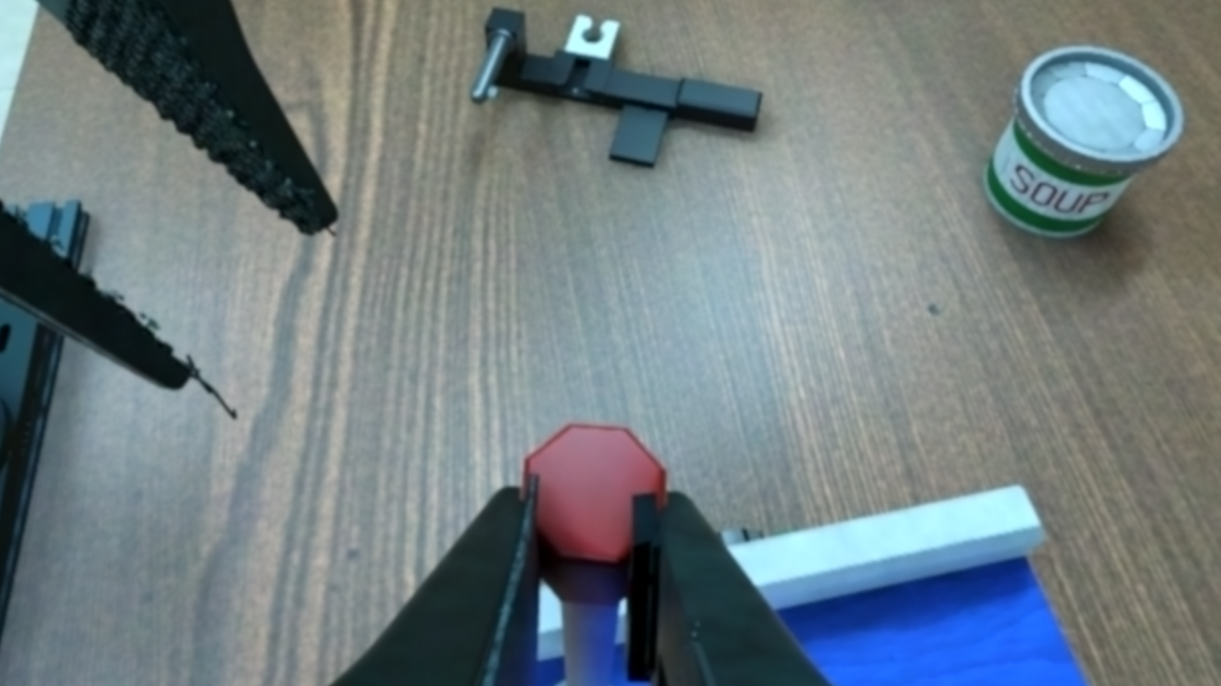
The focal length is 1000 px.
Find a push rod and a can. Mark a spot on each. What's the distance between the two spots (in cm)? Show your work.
Push rod: at (597, 456), depth: about 9.0 cm
Can: at (1061, 115), depth: about 49.1 cm
Difference in the image plane: about 26.3 cm
Depth difference = 49.1 - 9.0 = 40.1 cm
Total distance = sqrt(difference in the image plane^2 + depth difference^2) = sqrt(26.3^2 + 40.1^2) = 48.0 cm
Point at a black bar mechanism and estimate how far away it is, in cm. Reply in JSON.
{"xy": [521, 70], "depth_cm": 58.7}
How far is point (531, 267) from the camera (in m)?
0.527
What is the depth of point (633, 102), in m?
0.577
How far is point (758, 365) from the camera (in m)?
0.490
